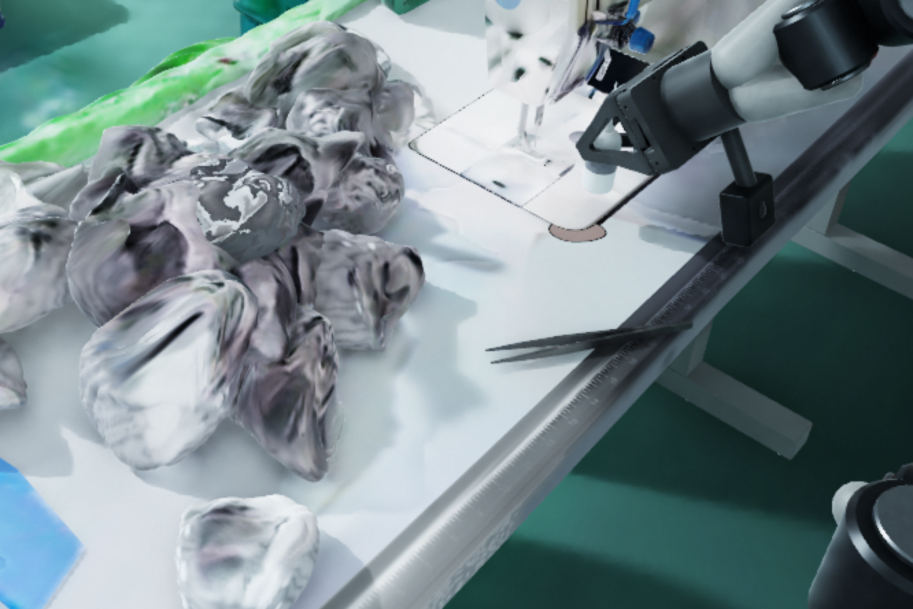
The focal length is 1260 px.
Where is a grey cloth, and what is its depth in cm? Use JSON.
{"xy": [141, 248], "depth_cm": 81.5}
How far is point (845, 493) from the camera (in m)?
0.560
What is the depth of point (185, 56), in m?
1.189
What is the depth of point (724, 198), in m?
0.891
